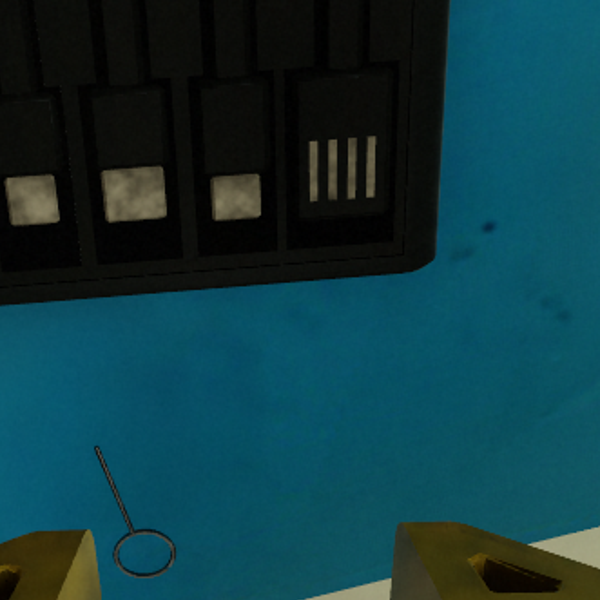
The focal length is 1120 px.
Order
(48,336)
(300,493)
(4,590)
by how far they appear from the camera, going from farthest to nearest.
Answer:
(300,493) → (48,336) → (4,590)

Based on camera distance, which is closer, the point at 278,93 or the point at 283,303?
the point at 278,93

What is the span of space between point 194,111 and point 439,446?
8.5cm

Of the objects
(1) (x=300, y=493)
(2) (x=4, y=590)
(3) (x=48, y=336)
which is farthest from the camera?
(1) (x=300, y=493)

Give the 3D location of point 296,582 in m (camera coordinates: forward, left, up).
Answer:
(0.207, 0.001, -0.052)

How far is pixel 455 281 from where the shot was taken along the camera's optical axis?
182mm

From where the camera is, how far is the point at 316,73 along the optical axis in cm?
13.7

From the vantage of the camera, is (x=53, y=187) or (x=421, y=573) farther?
(x=53, y=187)

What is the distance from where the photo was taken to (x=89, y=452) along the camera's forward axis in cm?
18.7

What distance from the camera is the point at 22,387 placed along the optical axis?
0.18m

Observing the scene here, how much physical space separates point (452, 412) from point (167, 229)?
0.07m

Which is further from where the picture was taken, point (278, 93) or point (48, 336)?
point (48, 336)

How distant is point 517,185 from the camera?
17.5 cm

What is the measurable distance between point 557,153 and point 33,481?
0.329ft

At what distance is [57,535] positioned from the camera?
0.291ft

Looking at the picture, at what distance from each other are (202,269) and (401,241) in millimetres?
26

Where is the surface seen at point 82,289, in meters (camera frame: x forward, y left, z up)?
(0.146, 0.029, 0.001)

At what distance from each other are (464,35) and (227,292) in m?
0.05

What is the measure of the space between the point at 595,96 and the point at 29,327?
0.302 feet

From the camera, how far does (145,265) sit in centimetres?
14.6

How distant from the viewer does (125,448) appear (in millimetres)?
188

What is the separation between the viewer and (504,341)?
0.617 ft

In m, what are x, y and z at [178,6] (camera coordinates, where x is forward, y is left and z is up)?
(0.131, 0.014, 0.034)
